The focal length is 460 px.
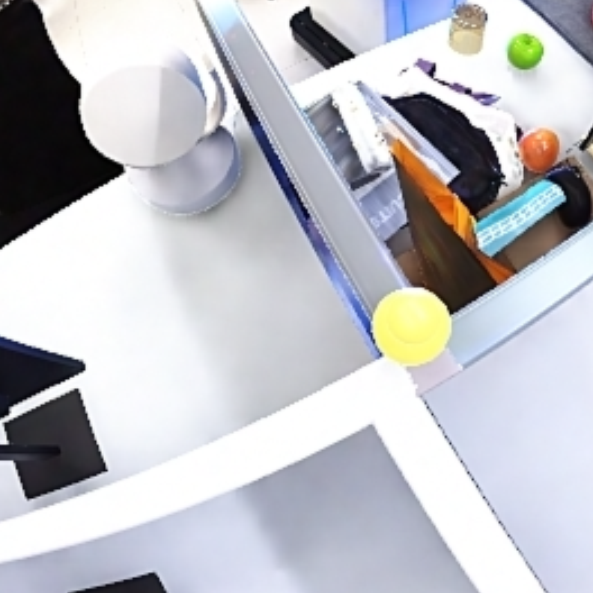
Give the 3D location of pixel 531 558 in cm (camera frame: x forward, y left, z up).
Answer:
(58.2, -33.3, -42.9)

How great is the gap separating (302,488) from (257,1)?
215.8 cm

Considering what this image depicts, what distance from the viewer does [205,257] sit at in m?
0.81

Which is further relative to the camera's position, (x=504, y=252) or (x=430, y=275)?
(x=504, y=252)

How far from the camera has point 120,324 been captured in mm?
810

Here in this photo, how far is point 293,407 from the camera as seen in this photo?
27.2 centimetres

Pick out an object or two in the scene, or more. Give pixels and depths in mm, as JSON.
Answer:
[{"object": "white fan", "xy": [135, 90], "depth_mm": 583}]

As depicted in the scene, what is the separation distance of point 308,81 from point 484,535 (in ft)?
2.82

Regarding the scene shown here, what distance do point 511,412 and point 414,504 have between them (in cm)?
20.2

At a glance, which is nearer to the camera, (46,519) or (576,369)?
(46,519)

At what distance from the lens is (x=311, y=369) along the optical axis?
2.382 ft

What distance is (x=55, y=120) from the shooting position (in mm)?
1047

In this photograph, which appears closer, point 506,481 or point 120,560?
point 506,481

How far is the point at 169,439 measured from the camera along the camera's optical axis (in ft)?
2.43

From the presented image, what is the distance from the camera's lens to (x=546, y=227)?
667 millimetres

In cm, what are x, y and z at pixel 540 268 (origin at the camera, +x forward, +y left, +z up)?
(25.9, -15.0, 1.3)

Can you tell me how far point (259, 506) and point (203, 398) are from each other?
0.20 m

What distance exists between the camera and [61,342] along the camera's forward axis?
0.83 meters
